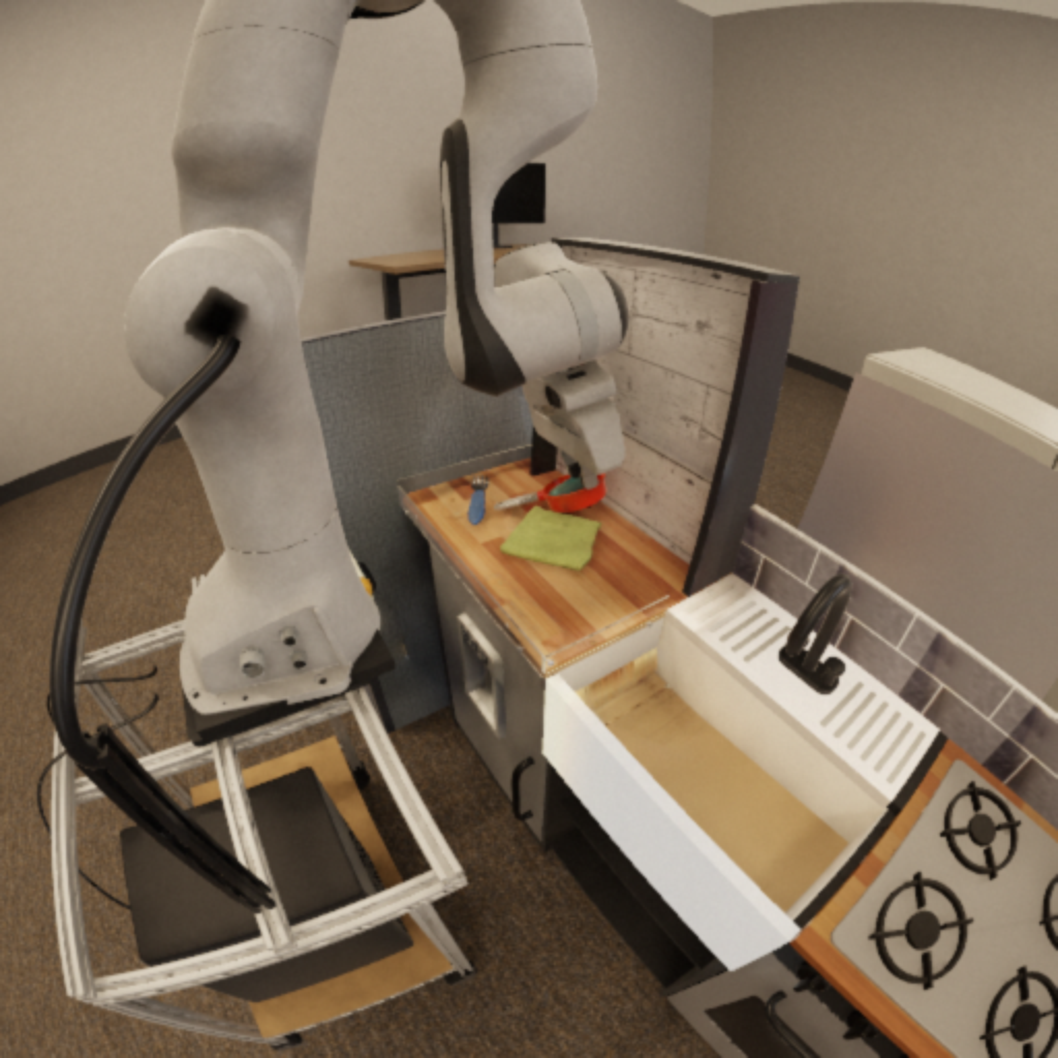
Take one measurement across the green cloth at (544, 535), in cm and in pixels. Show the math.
Physical size ≈ 9.9 cm
Edges: (516, 528), (590, 548)
Size in the image = √((590 − 516)² + (548 − 528)²) = 77 px
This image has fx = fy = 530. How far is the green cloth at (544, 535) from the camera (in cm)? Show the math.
Depth = focal length × physical size / size in the image = 530 × 9.9 / 77 = 68.1 cm
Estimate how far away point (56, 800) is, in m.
0.317
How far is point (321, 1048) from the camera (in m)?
0.477
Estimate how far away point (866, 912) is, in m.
0.267
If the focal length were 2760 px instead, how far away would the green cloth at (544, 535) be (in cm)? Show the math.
Depth = focal length × physical size / size in the image = 2760 × 9.9 / 77 = 354.9 cm
